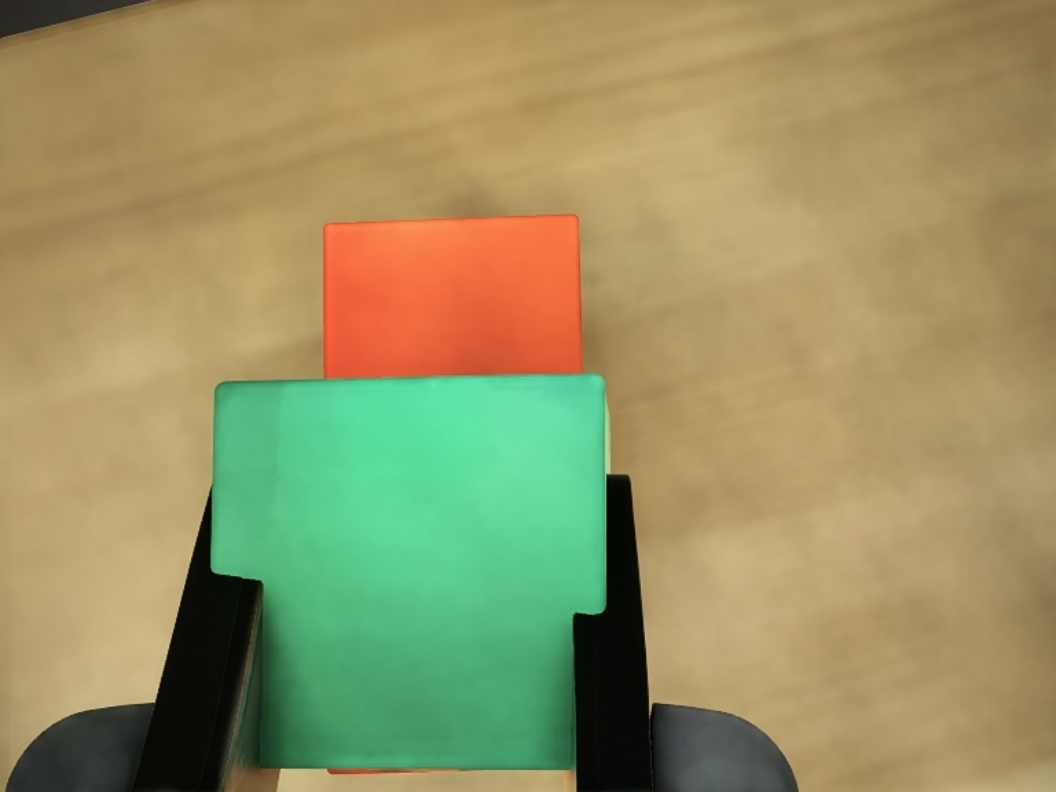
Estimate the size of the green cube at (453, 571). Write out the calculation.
True span ≈ 3.6 cm
Edge pixels: (211, 571), (606, 571)
Apparent span = 606 - 211 = 395 px
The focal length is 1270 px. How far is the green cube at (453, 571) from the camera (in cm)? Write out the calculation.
Depth = focal length * true span / apparent span = 1270 * 3.6 / 395 = 11.6 cm
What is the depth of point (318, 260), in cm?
23.8
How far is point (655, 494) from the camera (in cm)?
23.0
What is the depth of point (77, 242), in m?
0.239
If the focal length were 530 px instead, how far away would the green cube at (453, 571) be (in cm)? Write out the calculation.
Depth = focal length * true span / apparent span = 530 * 3.6 / 395 = 4.8 cm
